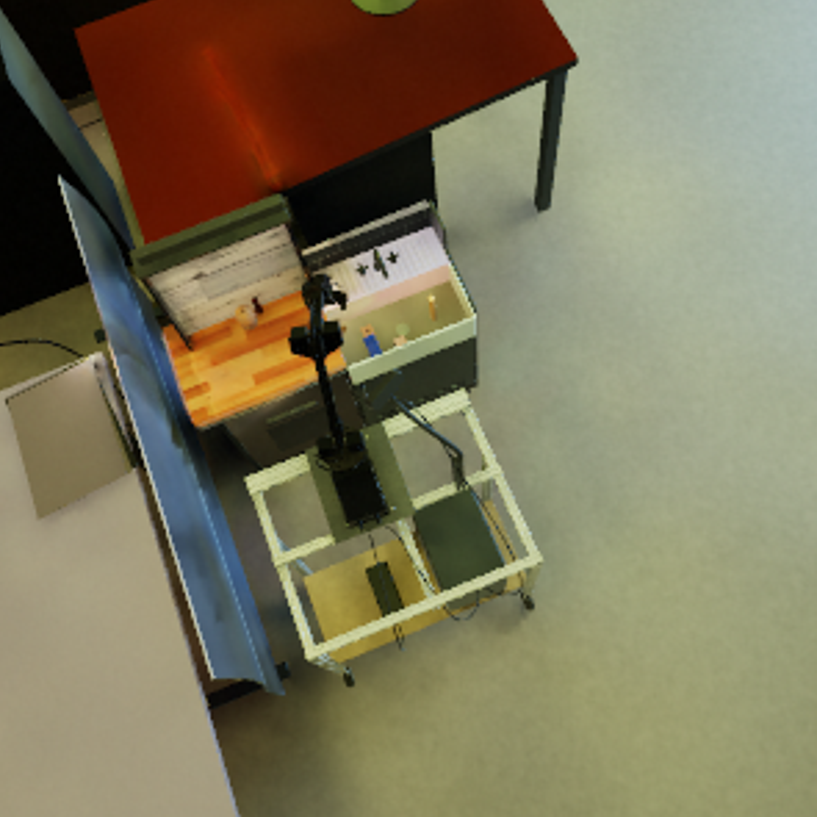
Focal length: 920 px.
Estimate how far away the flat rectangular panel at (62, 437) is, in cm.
200.2
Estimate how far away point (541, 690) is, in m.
2.419
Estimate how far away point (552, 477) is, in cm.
263.4
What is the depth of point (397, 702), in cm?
244.3
